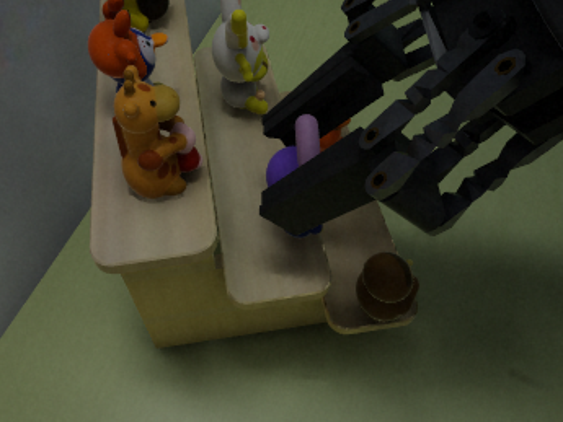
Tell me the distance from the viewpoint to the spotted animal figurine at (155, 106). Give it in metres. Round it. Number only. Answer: 0.18
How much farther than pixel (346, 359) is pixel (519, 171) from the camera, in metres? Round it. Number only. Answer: 0.09
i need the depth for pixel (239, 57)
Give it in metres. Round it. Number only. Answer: 0.28
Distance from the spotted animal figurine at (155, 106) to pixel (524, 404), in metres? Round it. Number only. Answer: 0.27
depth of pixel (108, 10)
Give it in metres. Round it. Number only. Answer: 0.22
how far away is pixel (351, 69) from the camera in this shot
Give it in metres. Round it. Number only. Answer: 0.21
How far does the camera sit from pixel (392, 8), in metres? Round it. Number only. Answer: 0.20
